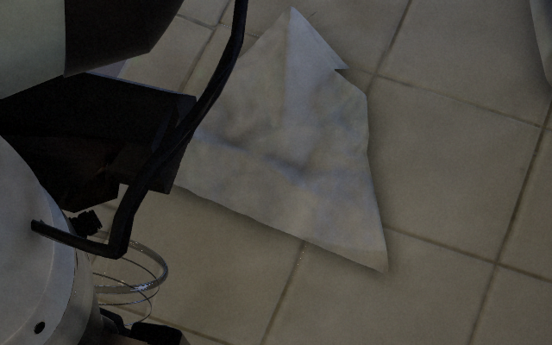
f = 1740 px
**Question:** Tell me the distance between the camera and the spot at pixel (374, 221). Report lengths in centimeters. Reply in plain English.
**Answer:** 103.6 cm from the camera.

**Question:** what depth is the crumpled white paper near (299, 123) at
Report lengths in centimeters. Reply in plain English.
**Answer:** The crumpled white paper near (299, 123) sits about 105.9 cm away.

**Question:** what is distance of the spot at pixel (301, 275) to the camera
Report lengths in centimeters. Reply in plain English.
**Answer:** Roughly 102.3 cm from the viewpoint.

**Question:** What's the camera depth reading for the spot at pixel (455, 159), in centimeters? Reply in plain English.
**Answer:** Around 108.1 cm.

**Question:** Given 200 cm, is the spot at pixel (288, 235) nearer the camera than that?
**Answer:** Yes.

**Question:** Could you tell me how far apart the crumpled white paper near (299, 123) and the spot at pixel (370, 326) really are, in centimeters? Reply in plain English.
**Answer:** About 13.6 cm, straight-line.

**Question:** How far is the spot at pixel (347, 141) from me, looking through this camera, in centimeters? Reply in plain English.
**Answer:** Estimated at 106.9 cm.

